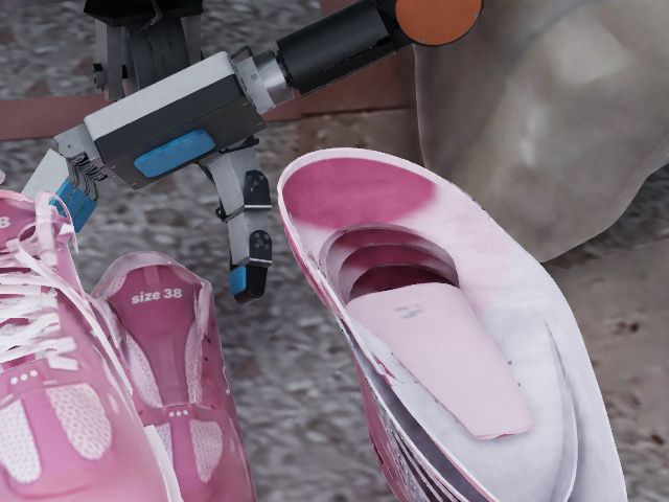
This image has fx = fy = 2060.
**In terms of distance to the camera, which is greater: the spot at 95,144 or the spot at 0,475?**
the spot at 95,144

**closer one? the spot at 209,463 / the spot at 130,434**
the spot at 130,434

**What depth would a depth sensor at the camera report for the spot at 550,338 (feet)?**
4.1 ft

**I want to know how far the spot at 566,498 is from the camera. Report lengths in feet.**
3.9 ft

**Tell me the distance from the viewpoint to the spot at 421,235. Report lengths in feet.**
4.3 ft

